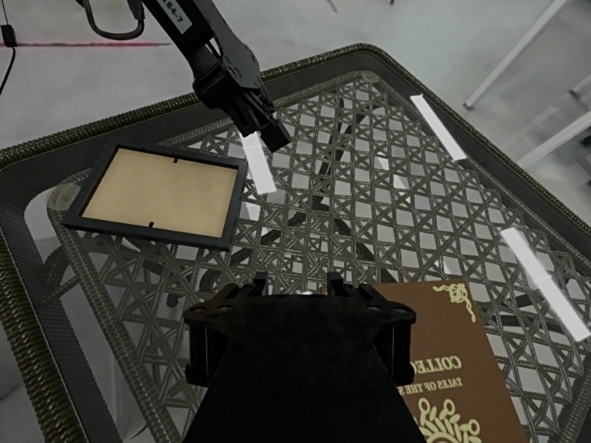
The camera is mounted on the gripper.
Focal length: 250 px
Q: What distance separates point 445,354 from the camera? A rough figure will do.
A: 21 centimeters.
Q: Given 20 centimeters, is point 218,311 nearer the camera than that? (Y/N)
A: Y.
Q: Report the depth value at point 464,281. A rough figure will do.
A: 25 centimeters.
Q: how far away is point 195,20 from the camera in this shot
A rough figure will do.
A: 15 centimeters.
